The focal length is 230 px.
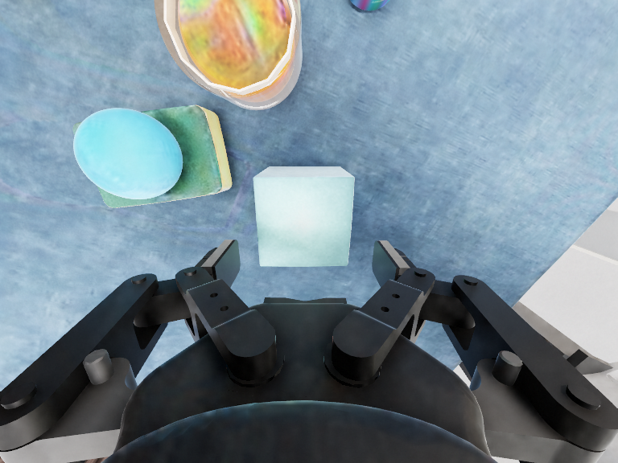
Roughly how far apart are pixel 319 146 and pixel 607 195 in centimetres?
30.0

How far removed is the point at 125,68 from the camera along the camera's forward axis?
19.9cm

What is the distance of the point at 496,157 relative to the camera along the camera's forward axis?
0.22m

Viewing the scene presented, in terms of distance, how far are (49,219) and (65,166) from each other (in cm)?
6.4

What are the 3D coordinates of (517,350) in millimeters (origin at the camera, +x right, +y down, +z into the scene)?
(58, 33, 64)

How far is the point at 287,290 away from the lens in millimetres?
276

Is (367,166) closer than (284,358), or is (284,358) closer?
(284,358)

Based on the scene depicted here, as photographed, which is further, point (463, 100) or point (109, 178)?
point (463, 100)

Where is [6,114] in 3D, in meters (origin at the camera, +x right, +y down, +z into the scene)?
(-0.275, -0.106, 0.211)

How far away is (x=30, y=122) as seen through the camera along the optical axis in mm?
213

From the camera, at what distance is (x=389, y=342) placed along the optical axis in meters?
0.06

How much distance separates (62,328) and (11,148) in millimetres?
218

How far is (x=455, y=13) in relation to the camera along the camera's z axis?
0.19 meters

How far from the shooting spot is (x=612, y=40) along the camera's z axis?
7.59 inches

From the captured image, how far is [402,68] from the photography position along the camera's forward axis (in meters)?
0.20

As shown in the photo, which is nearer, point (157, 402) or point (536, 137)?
point (157, 402)

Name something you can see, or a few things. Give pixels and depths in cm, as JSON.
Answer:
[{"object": "blue ball", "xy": [124, 157], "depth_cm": 14.1}, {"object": "pale cube", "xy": [302, 202], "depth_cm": 16.8}]

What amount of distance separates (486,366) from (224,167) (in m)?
0.22
